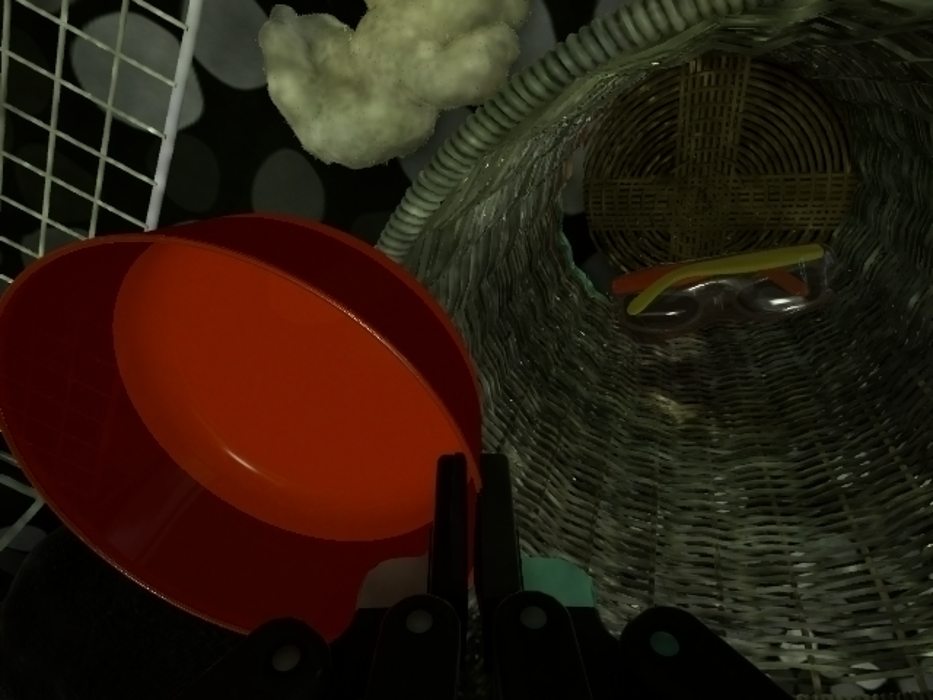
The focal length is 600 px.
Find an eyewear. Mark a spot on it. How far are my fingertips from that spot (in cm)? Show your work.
Where the fingertips would meet: at (475, 486), depth ~ 13.5 cm
Eyewear: at (662, 299), depth ~ 41.1 cm
Forward = object depth - fingertip depth = 41.1 - 13.5 = 27.6 cm
Right of the fingertips ~ 13.1 cm
Down from the fingertips ~ -6.5 cm
Distance = sqrt(forward**2 + right**2 + down**2) = sqrt(27.6**2 + 13.1**2 + (-6.5)**2) = 31.2 cm
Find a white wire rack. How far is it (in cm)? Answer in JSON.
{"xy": [184, 75], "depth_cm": 28.5}
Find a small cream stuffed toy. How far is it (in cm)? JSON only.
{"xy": [389, 86], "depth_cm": 35.8}
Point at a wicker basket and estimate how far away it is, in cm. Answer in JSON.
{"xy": [483, 261], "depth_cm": 28.9}
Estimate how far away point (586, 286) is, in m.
0.432
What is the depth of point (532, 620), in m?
0.089
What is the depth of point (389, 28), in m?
0.348
